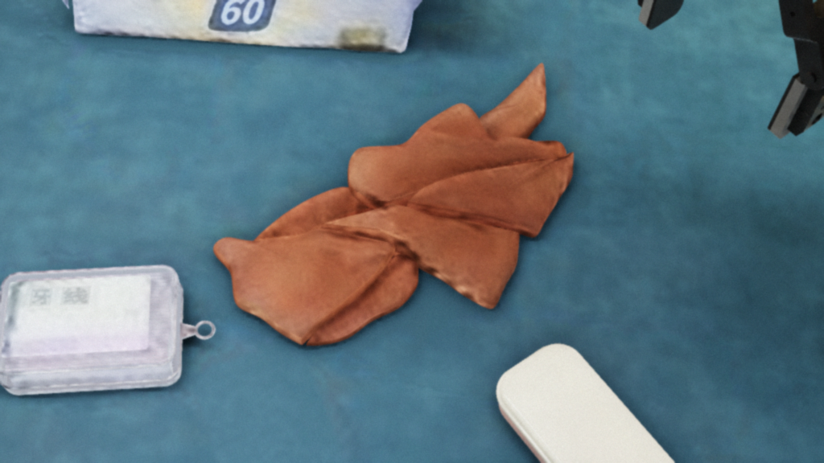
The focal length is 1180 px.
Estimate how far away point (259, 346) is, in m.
0.621
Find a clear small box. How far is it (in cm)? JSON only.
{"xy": [59, 344], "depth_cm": 59.0}
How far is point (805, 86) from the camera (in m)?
0.477
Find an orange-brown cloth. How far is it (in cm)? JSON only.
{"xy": [469, 206], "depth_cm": 64.9}
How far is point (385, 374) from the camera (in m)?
0.615
